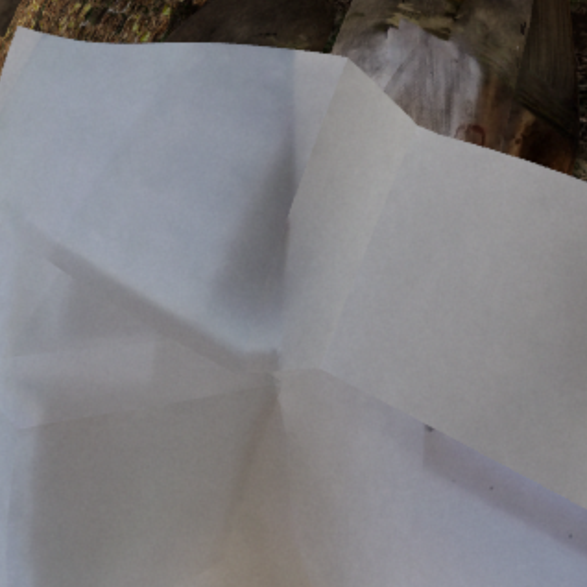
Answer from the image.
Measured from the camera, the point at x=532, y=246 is 8.1 cm away.
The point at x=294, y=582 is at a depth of 21.7 cm.
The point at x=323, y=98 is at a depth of 7.1 cm.
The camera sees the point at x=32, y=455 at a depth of 12.9 cm.
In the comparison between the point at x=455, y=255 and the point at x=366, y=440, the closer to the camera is the point at x=455, y=255.
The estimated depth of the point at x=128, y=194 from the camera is 10.1 cm.
